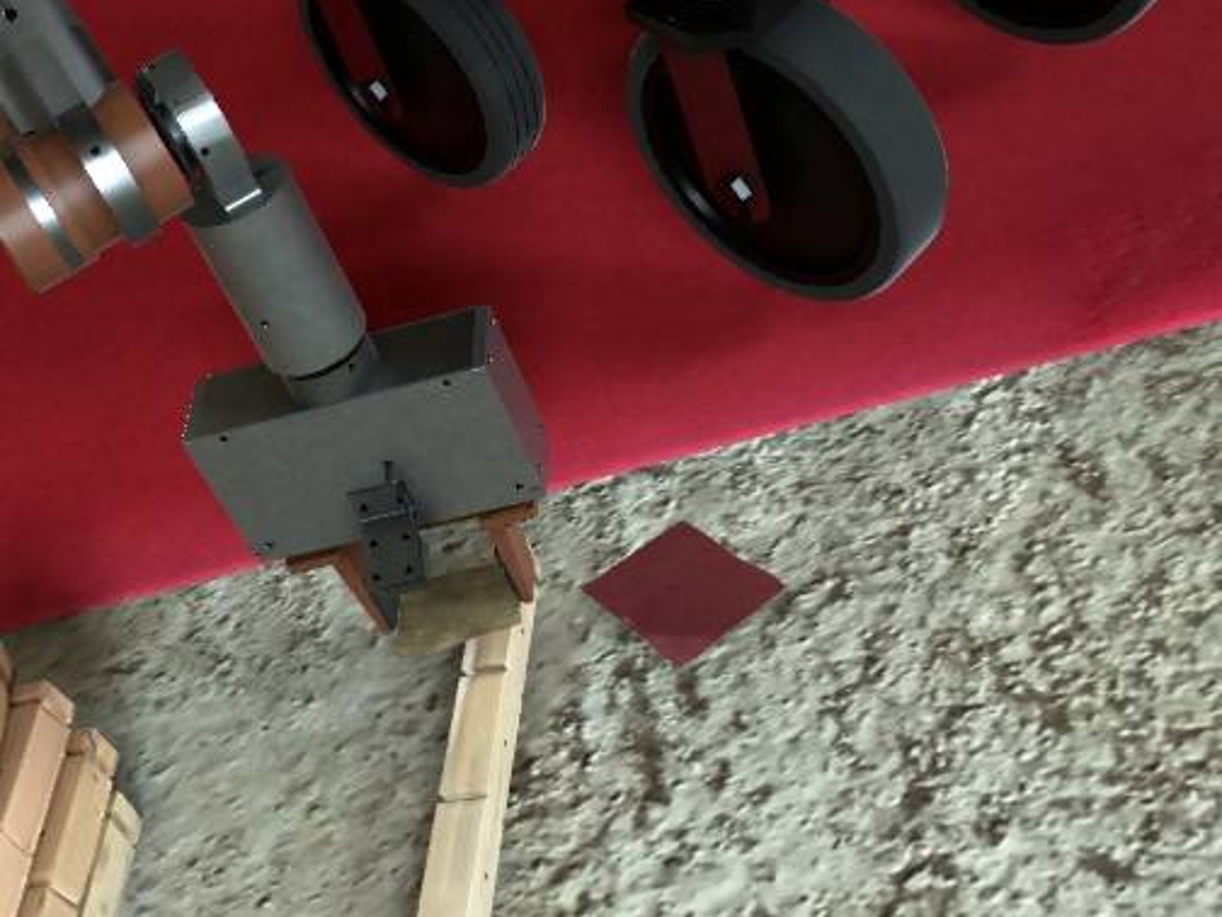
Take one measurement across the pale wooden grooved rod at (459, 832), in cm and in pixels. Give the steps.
True span: about 3.3 cm
Edges: (431, 828), (501, 839)
Span in the image = sqrt((501 - 431)^2 + (839 - 828)^2) = 71 px
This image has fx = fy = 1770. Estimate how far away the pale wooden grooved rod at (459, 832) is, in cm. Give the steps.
Distance from the camera = focal length * true span / span in the image = 1770 * 3.3 / 71 = 82.3 cm
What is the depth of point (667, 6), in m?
0.88
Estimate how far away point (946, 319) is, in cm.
97.9
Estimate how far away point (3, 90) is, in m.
0.68
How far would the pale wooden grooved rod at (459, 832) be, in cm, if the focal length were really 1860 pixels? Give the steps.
Distance from the camera = focal length * true span / span in the image = 1860 * 3.3 / 71 = 86.5 cm
